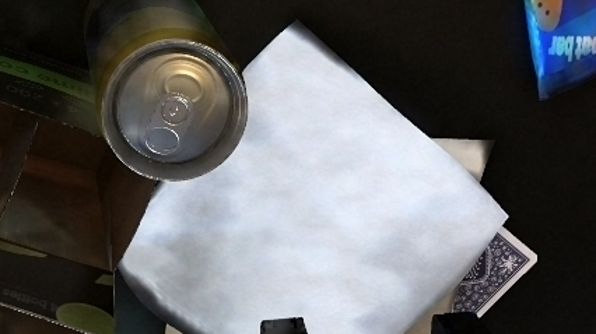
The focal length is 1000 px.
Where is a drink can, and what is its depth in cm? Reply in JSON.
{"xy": [176, 73], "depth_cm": 36.5}
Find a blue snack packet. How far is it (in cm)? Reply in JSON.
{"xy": [557, 28], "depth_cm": 51.2}
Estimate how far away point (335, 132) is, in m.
0.525
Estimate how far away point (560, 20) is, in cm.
51.1
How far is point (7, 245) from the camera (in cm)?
41.1
